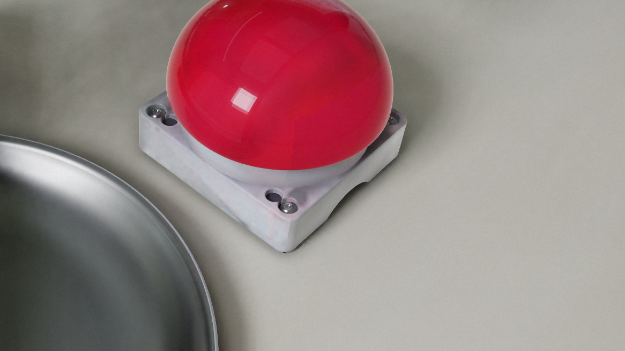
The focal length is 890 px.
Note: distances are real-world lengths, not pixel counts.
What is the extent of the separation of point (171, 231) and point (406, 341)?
3.76 inches

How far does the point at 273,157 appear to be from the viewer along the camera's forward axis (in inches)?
12.61

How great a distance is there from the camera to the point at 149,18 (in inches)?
17.06

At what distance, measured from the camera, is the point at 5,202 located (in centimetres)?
34.3

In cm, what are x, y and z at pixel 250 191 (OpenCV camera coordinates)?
(-2.3, 0.6, 33.6)

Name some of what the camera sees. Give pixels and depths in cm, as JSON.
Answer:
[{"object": "red button", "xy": [265, 96], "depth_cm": 31.3}]

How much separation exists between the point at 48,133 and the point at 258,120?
0.109 meters

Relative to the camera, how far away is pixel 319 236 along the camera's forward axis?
355 millimetres

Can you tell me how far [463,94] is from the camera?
42.5cm

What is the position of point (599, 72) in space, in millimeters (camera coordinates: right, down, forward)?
(147, -53, 451)

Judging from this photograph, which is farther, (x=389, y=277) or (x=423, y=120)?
(x=423, y=120)

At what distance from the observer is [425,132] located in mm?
403

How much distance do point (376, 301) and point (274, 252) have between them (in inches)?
1.73

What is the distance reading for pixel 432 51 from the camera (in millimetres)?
445

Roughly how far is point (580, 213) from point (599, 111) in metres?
0.072

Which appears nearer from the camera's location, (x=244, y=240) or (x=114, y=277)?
(x=114, y=277)

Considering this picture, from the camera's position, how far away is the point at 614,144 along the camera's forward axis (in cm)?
41.5

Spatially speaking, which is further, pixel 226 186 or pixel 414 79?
pixel 414 79
